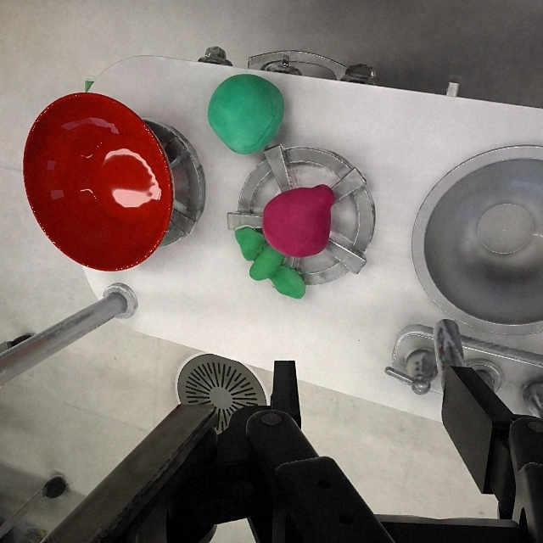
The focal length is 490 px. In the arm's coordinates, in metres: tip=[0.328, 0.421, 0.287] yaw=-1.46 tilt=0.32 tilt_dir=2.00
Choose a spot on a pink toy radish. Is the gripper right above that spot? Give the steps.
Pink toy radish: at (300, 222)
Going straight down, the gripper lands at: (415, 212)
Error right in the image ≈ -0.087 m
Error up in the image ≈ -0.004 m
Image right, in the arm's axes = (cos(yaw), sin(yaw)) = (cos(-1.46), sin(-1.46)) = (0.111, -0.994)
Image up, in the arm's axes = (-sin(yaw), cos(yaw)) = (0.994, 0.111)
Move = error right · image right + error up · image up = -0.087 · (0.111, -0.994) + (-0.004) · (0.994, 0.111) = (-0.014, 0.086) m
Target = tip + move = (0.328, 0.421) + (-0.014, 0.086) = (0.314, 0.507) m
Length of the move = √((-0.014)² + 0.086²) = 0.087 m
Lined up (within 0.02 m)? 0.087 ≥ 0.02, so no
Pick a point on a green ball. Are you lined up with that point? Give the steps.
Green ball: at (238, 104)
Going straight down, the gripper lands at: (415, 212)
Error right in the image ≈ -0.145 m
Error up in the image ≈ 0.086 m
Image right, in the arm's axes = (cos(yaw), sin(yaw)) = (cos(-1.46), sin(-1.46)) = (0.111, -0.994)
Image up, in the arm's axes = (-sin(yaw), cos(yaw)) = (0.994, 0.111)
Move = error right · image right + error up · image up = -0.145 · (0.111, -0.994) + 0.086 · (0.994, 0.111) = (0.069, 0.154) m
Target = tip + move = (0.328, 0.421) + (0.069, 0.154) = (0.397, 0.575) m
Length of the move = √(0.069² + 0.154²) = 0.169 m
Lined up (within 0.02 m)? 0.169 ≥ 0.02, so no
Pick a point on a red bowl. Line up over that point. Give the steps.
Red bowl: at (100, 176)
Going straight down, the gripper lands at: (415, 212)
Error right in the image ≈ -0.309 m
Error up in the image ≈ 0.012 m
Image right, in the arm's axes = (cos(yaw), sin(yaw)) = (cos(-1.46), sin(-1.46)) = (0.111, -0.994)
Image up, in the arm's axes = (-sin(yaw), cos(yaw)) = (0.994, 0.111)
Move = error right · image right + error up · image up = -0.309 · (0.111, -0.994) + 0.012 · (0.994, 0.111) = (-0.022, 0.308) m
Target = tip + move = (0.328, 0.421) + (-0.022, 0.308) = (0.306, 0.729) m
Length of the move = √((-0.022)² + 0.308²) = 0.309 m
Lined up before moving (within 0.02 m)? 0.309 ≥ 0.02, so no
